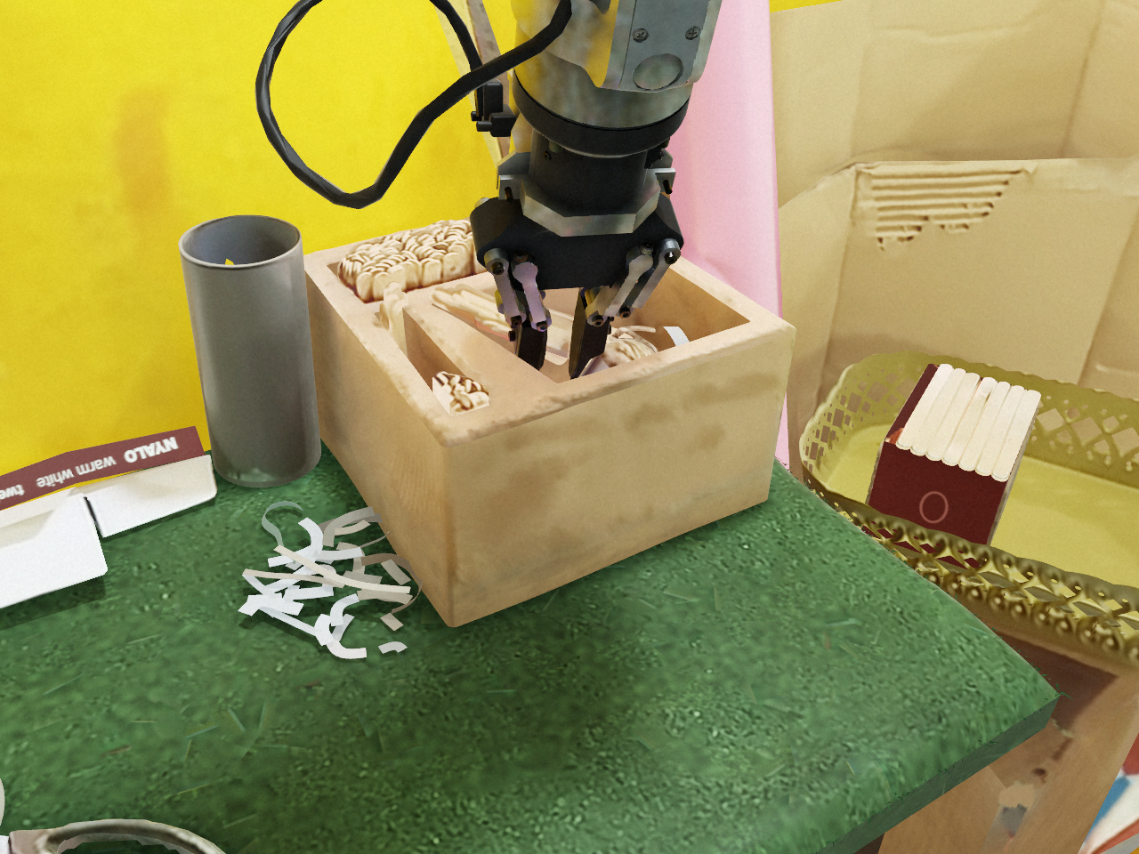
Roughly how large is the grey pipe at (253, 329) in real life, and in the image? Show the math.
Actual span ≈ 14.4 cm
Endpoints: (236, 215), (277, 485)
Span in pixels = √((277 − 236)² + (485 − 215)²) = 273 px
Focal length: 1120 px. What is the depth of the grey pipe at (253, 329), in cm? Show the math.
Depth = focal length × actual span ÷ span in pixels = 1120 × 14.4 ÷ 273 = 59.1 cm
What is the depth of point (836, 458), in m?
0.768
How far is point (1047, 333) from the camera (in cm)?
85.6
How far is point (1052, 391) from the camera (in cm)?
74.7
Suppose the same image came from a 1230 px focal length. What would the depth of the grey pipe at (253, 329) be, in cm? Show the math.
Depth = focal length × actual span ÷ span in pixels = 1230 × 14.4 ÷ 273 = 64.9 cm
